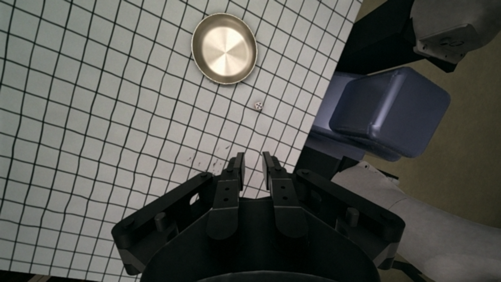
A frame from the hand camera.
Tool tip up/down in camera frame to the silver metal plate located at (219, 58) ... up
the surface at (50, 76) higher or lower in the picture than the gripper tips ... higher
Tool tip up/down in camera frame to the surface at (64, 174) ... down
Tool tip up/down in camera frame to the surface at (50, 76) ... up
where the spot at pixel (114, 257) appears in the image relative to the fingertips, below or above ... below
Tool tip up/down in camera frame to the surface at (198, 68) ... up
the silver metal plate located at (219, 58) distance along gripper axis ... 0.233 m
